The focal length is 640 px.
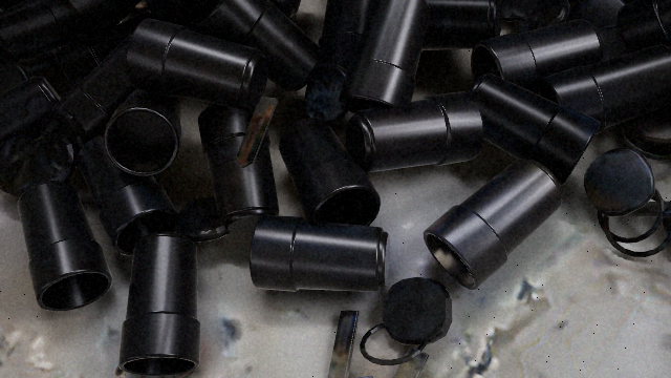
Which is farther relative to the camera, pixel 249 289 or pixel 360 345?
pixel 249 289

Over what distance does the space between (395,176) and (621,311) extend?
0.294ft

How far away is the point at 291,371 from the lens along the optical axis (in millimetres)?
212

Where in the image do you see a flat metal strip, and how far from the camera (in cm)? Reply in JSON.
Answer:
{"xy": [337, 361], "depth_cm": 20.8}

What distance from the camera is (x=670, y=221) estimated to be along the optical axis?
0.21m

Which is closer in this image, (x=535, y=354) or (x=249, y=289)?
(x=535, y=354)

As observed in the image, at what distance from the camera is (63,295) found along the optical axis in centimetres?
23.1

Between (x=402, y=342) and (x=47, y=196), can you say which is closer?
(x=402, y=342)

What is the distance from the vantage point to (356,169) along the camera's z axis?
21.4 cm

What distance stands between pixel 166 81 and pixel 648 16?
0.17 m

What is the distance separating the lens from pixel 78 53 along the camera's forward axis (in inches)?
10.17

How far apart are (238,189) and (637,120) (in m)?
0.15

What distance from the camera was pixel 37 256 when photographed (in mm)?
217

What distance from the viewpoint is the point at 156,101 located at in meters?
0.23

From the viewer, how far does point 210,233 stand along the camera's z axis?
226 millimetres

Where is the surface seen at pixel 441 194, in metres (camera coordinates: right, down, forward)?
(0.039, 0.002, 0.235)

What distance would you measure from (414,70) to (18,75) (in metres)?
0.17

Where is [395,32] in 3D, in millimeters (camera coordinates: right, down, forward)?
(21, -54, 221)
